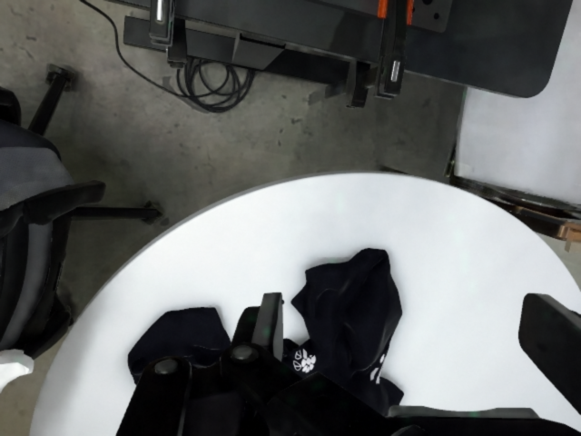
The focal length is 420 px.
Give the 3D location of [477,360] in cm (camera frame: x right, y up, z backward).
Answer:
(28.9, -21.9, -64.8)

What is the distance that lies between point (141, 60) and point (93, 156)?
11.47 inches

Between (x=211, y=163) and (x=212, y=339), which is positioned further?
(x=211, y=163)

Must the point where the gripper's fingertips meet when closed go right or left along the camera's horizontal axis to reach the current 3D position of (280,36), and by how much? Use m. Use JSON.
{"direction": "left", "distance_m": 0.049}

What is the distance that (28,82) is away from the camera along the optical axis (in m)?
1.08

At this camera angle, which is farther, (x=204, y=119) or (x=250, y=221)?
(x=204, y=119)

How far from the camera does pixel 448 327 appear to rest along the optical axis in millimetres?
625

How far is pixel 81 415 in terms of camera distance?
55.9cm

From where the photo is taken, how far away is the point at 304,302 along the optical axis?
22.34 inches

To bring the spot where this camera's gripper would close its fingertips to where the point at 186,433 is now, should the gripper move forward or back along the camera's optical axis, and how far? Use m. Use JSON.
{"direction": "back", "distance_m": 0.064}

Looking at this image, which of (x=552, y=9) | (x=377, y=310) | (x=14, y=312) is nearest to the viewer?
(x=552, y=9)

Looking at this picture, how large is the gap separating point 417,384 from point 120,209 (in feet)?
2.72

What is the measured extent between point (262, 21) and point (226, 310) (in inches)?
13.93

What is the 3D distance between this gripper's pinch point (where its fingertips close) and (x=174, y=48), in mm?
356

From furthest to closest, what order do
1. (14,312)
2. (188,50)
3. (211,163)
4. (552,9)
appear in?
(211,163)
(188,50)
(14,312)
(552,9)

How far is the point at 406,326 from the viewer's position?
2.007ft

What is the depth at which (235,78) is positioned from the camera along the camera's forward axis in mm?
1169

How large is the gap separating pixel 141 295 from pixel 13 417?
112.7 cm

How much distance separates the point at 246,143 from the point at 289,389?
116.3 centimetres

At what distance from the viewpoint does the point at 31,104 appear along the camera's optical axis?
3.599 ft

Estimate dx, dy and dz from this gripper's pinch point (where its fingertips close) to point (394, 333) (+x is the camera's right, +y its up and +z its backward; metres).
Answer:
(0.111, -0.135, -0.447)

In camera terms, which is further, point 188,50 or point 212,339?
point 188,50

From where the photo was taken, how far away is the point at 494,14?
418 millimetres

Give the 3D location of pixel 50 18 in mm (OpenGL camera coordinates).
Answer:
(-604, 502, -1059)

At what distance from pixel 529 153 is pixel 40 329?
3.547ft

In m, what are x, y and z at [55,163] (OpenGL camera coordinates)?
(-0.409, 0.096, -0.734)

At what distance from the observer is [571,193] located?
98.0 centimetres
